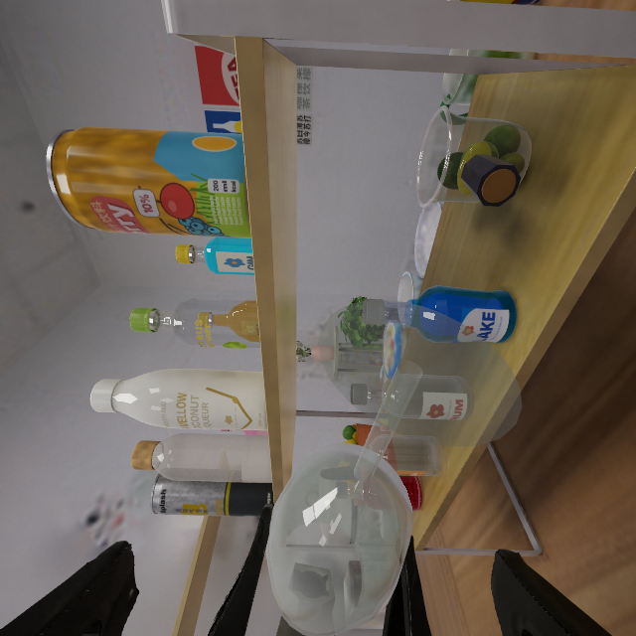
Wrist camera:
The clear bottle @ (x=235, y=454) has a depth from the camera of thirteen inches.
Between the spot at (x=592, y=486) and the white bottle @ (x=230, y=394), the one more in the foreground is the white bottle @ (x=230, y=394).
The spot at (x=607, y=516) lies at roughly thirteen inches from the camera.
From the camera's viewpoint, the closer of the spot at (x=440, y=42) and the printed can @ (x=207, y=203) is the spot at (x=440, y=42).
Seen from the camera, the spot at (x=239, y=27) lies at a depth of five inches.
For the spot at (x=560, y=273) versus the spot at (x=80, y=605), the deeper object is the spot at (x=560, y=273).
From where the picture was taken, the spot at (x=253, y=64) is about five inches away.
